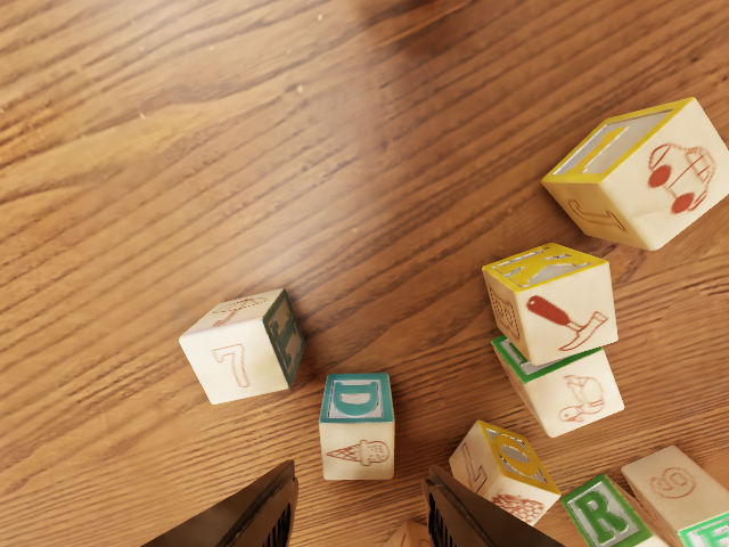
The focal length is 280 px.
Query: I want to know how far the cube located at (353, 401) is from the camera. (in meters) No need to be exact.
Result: Around 0.12 meters
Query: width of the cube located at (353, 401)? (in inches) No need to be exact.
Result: Around 1 inch
